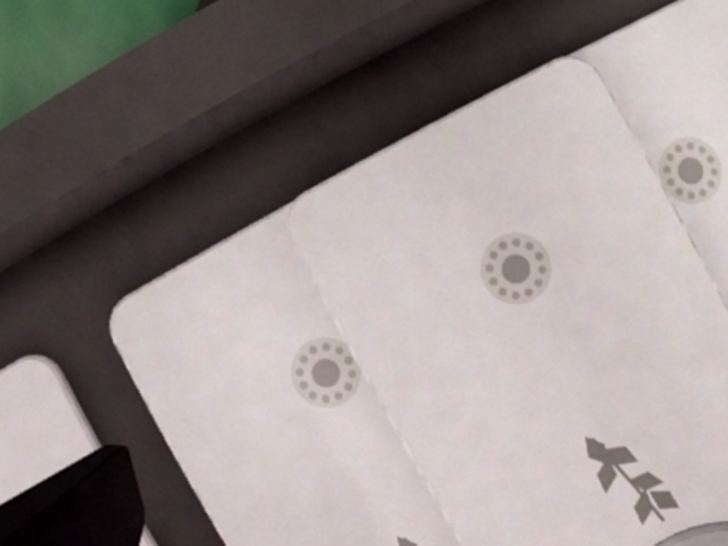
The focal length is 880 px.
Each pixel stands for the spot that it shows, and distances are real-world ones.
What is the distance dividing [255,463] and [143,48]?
0.084 metres

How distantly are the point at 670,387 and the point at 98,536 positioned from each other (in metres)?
0.116

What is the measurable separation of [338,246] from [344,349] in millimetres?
21

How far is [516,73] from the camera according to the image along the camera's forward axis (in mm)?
179

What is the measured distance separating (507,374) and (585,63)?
6.5 centimetres

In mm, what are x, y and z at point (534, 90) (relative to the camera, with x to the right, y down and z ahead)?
(34, -37, 172)

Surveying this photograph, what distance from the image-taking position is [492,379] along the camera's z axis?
17.1cm

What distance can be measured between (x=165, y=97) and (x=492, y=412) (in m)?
0.087

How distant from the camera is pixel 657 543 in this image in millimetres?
168

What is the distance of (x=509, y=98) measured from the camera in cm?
17.3

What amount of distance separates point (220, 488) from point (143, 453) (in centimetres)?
1.8

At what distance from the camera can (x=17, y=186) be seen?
0.159 metres

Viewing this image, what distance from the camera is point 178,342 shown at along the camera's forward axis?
0.177 m

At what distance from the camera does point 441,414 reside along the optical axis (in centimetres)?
17.1

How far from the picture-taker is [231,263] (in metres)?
0.177

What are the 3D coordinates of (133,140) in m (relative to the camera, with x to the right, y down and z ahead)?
(-0.043, -0.024, 0.158)

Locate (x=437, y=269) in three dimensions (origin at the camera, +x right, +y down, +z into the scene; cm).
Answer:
(1.4, -0.1, 17.2)

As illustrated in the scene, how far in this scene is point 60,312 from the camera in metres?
0.182
